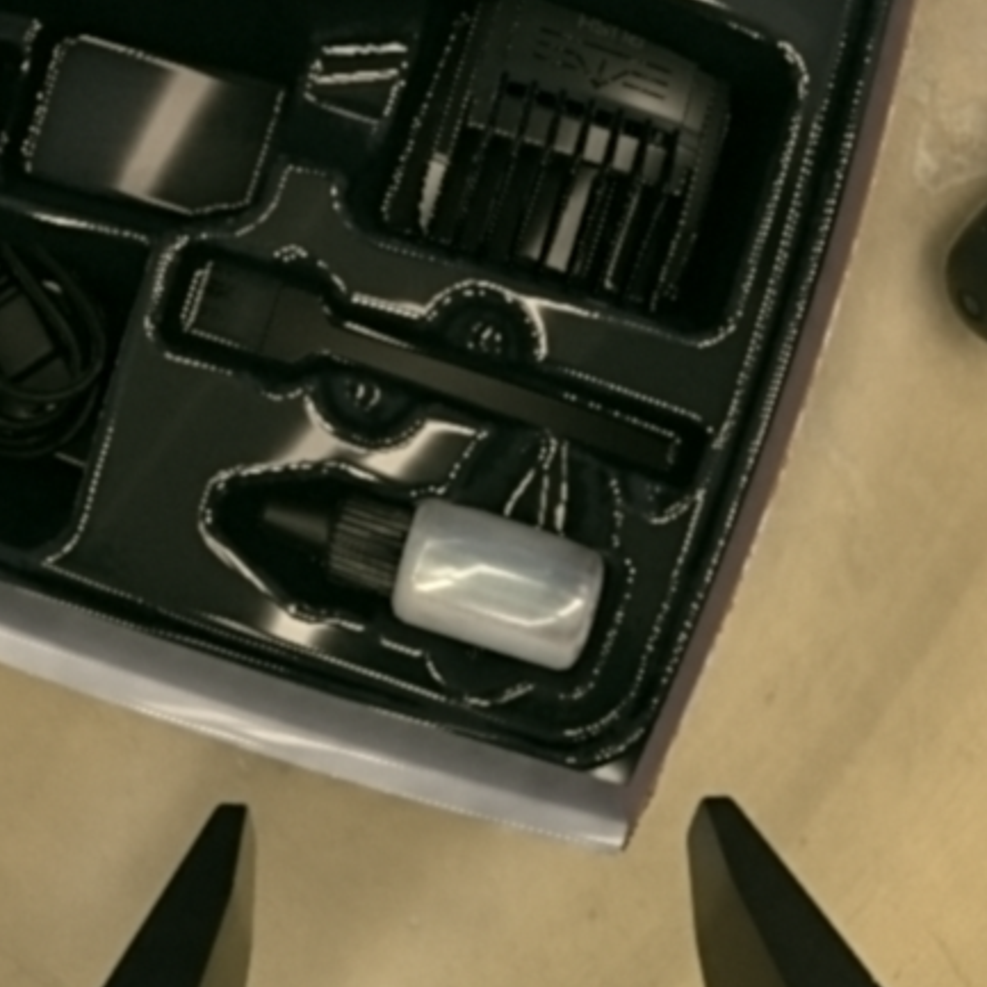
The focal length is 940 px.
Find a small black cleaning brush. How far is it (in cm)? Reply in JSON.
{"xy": [308, 317], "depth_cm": 14.5}
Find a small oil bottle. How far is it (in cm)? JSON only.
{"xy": [543, 600], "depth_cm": 14.3}
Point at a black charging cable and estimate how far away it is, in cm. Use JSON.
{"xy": [19, 372], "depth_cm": 16.9}
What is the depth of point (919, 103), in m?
0.179
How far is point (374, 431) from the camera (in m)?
0.142
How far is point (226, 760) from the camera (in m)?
0.211
